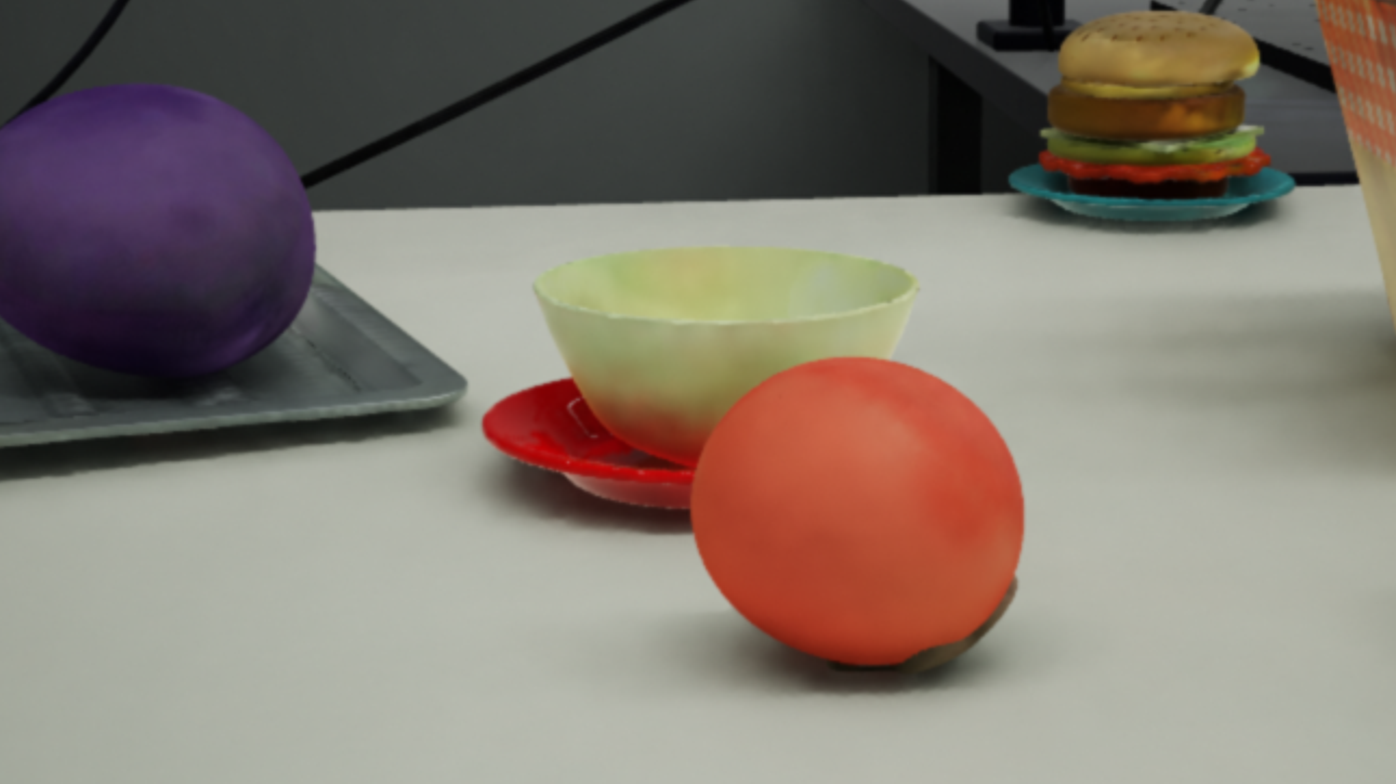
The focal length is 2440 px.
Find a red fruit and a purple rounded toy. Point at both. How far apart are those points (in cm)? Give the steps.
Red fruit: at (873, 492), depth ≈ 38.2 cm
Purple rounded toy: at (100, 280), depth ≈ 56.1 cm
Gap across the image ≈ 17.7 cm
Depth gap = 56.1 - 38.2 = 17.9 cm
Total distance = √(gap across the image² + depth gap²) = √(17.7² + 17.9²) = 25.2 cm
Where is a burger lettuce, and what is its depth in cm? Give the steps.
Location: (1206, 154)
Edges: (1054, 153), (1252, 149)
Apparent size = √((1252 - 1054)² + (153 - 149)²) = 198 px
True size ≈ 6.7 cm
Depth = focal length · true size / apparent size = 2440 · 6.7 / 198 = 82.6 cm
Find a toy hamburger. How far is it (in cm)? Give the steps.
Location: (1109, 61)
Edges: (1060, 47), (1257, 47)
Apparent size = 1257 - 1060 = 197 px
True size ≈ 6.7 cm
Depth = focal length · true size / apparent size = 2440 · 6.7 / 197 = 83.0 cm
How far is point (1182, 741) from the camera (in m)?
0.377
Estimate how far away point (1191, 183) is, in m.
0.827
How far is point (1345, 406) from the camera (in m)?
0.580
